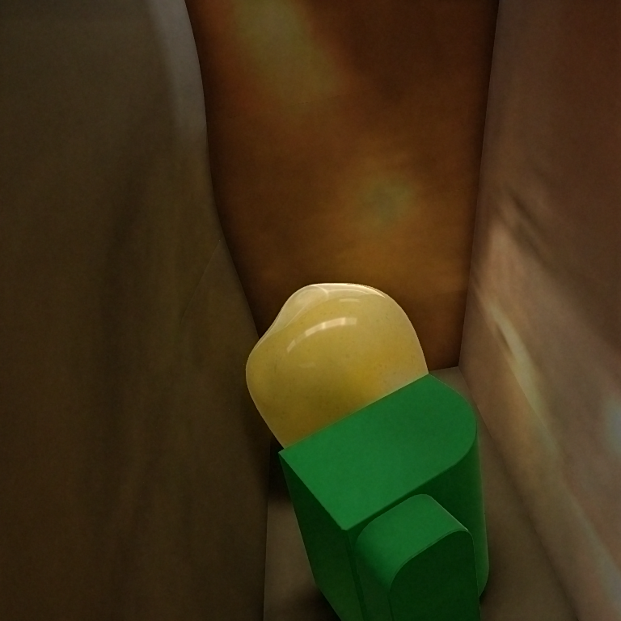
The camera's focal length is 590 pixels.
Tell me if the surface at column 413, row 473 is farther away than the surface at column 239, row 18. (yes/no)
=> No
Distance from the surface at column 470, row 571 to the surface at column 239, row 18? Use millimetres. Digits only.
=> 212
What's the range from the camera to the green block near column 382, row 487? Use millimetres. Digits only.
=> 157
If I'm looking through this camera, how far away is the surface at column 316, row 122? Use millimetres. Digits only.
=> 252
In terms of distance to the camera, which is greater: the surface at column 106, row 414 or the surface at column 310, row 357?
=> surface at column 310, row 357
